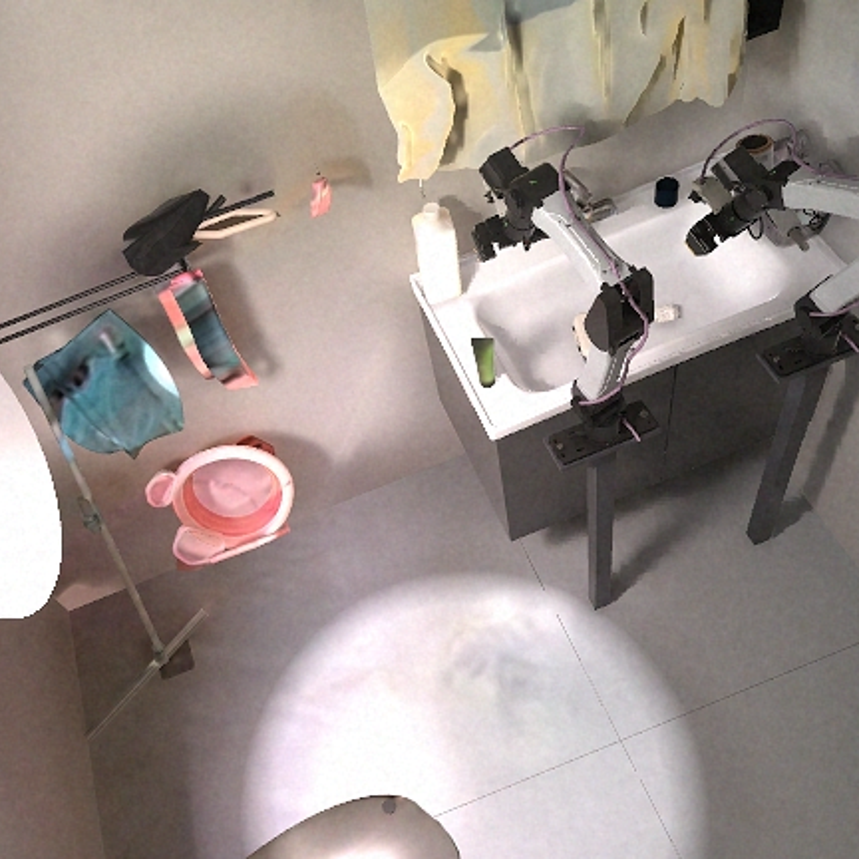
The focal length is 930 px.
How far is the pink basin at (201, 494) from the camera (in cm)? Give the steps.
Real size ≈ 30.9 cm
Edge pixels: (180, 521), (290, 472)
Size in the image = √((290 - 180)² + (521 - 472)²) = 120 px
Depth = focal length · real size / size in the image = 930 · 30.9 / 120 = 239.5 cm
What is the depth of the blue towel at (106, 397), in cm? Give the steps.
Real size ≈ 25.9 cm
Edge pixels: (62, 431), (160, 358)
Size in the image = √((160 - 62)² + (431 - 358)²) = 122 px
Depth = focal length · real size / size in the image = 930 · 25.9 / 122 = 197.4 cm
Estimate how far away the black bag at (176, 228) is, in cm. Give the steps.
Real size ≈ 18.2 cm
Edge pixels: (128, 262), (206, 208)
Size in the image = √((206 - 128)² + (262 - 208)²) = 95 px
Depth = focal length · real size / size in the image = 930 · 18.2 / 95 = 178.2 cm
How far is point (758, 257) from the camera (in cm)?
202.7
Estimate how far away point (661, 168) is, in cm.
214.2
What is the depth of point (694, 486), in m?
2.58
